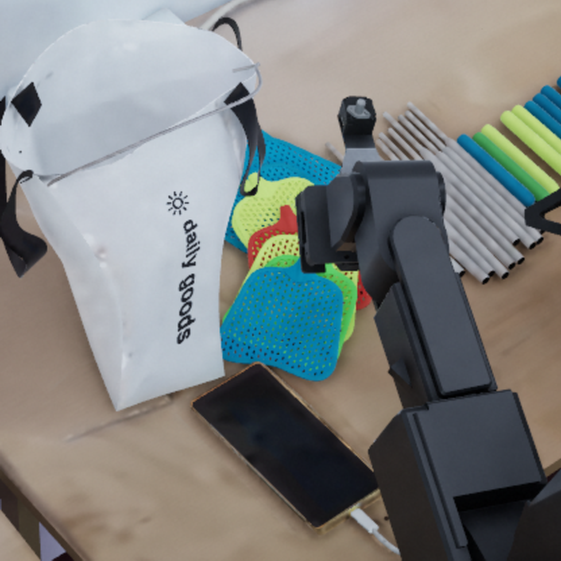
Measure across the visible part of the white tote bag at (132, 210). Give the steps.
Physical size ≈ 32.4 cm
Edges: (132, 20), (132, 405)
Size in pixels = 405 − 20 = 385 px
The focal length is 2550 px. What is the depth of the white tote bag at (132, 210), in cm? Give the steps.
Distance from the camera = focal length × physical size / size in pixels = 2550 × 32.4 / 385 = 214.6 cm
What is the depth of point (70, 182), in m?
1.981
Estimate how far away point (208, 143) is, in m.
2.036
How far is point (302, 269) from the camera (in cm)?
209.4
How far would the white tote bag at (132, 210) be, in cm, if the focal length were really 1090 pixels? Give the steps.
Distance from the camera = focal length × physical size / size in pixels = 1090 × 32.4 / 385 = 91.7 cm
